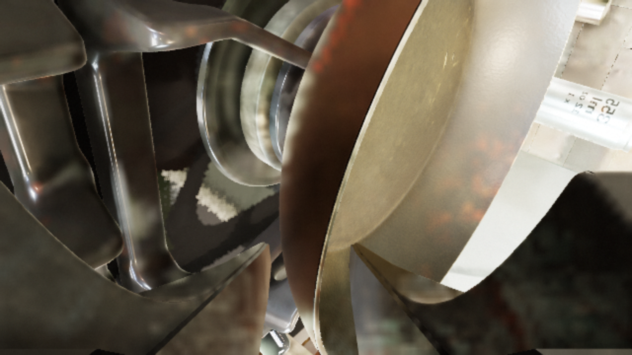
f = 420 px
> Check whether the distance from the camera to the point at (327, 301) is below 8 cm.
no
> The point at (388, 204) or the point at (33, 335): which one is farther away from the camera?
the point at (388, 204)
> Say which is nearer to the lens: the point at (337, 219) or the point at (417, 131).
the point at (337, 219)
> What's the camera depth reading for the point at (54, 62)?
approx. 7.7 cm
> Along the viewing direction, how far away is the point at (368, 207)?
approx. 21.1 cm
